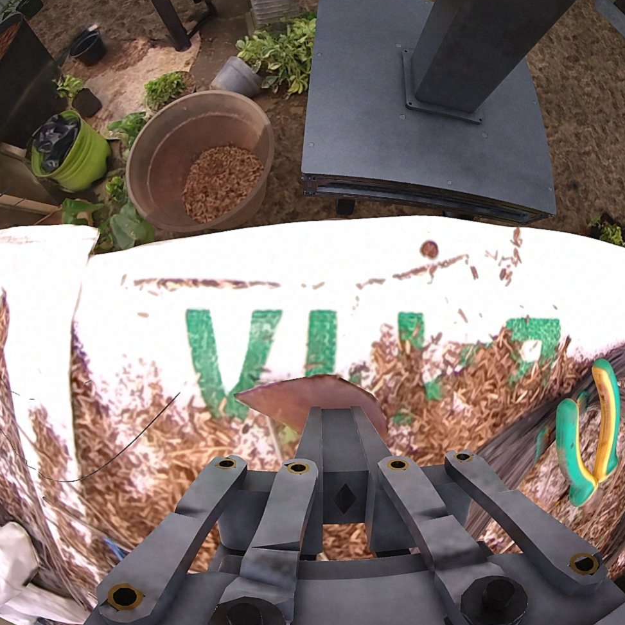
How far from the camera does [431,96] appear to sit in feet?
1.55

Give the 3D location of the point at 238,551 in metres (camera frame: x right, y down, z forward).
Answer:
(-0.022, 0.070, 0.070)

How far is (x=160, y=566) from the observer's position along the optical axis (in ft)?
0.12

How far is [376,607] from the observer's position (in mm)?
33

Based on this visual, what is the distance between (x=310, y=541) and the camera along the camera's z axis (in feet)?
0.23

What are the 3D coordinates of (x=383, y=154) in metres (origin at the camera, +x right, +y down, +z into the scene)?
(0.131, -0.294, 0.518)

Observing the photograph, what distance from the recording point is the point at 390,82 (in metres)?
0.51

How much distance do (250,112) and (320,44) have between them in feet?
0.81

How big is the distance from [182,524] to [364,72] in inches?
28.46

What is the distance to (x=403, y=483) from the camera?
0.06 m

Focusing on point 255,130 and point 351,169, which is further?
point 255,130

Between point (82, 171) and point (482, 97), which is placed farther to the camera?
point (82, 171)

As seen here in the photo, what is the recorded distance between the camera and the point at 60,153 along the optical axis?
2.224ft

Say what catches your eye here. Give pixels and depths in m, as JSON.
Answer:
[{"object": "small black pot", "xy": [85, 96], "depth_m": 0.818}, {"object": "empty black pot", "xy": [87, 51], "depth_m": 0.782}, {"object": "brown round basin", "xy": [223, 185], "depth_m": 0.866}, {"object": "green bucket", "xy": [68, 134], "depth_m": 0.672}]

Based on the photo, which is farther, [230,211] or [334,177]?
[230,211]

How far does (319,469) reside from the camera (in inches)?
3.22

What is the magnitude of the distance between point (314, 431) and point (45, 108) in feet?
5.29

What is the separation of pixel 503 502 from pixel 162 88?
3.749ft
